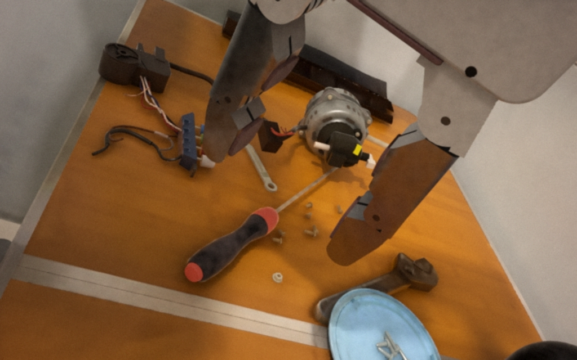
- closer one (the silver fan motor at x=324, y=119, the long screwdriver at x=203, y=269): long screwdriver
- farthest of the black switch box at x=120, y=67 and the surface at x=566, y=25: black switch box at x=120, y=67
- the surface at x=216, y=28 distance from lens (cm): 80.6
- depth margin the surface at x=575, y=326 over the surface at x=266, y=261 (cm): 12.5
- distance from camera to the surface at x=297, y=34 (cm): 28.0
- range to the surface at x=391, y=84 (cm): 96.2
